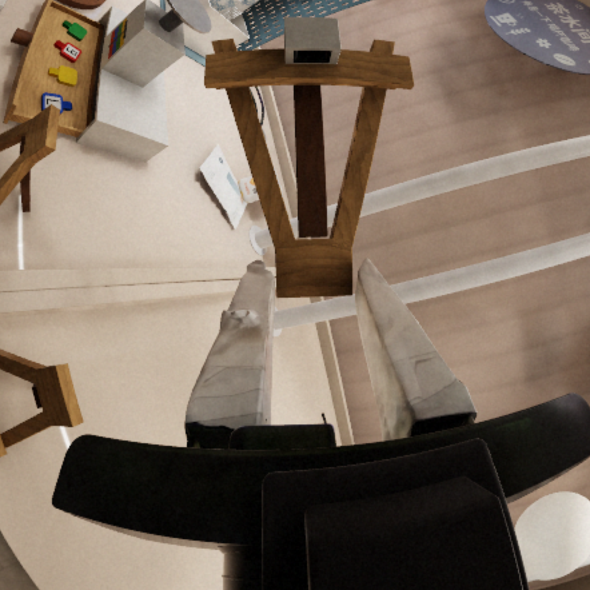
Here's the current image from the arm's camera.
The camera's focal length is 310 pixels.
whats closer to the camera the box-shaped stand at (122,94) or the easel at (311,40) the easel
what is distance between the box-shaped stand at (122,94) and the white flat packet at (219,184) 21.9 centimeters
Depth estimate for the white flat packet at (219,184), please. 45.9 centimeters
Camera-to-pixel (297,131) range? 12.0 centimeters
